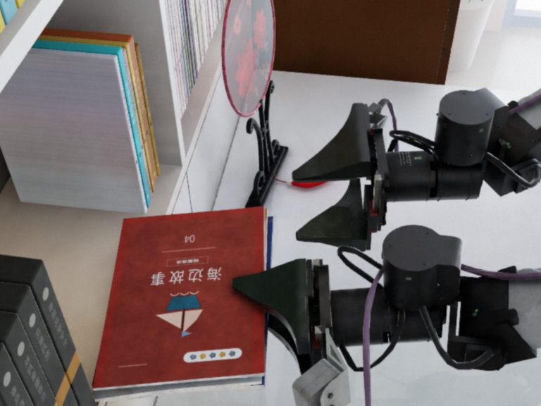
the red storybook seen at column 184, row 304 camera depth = 76.1 cm
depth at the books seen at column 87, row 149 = 84.4 cm
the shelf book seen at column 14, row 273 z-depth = 55.2 cm
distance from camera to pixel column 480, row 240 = 112.2 cm
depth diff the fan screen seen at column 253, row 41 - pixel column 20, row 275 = 50.4 cm
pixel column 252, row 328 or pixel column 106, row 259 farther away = Pixel column 106, row 259
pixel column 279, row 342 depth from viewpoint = 100.1 cm
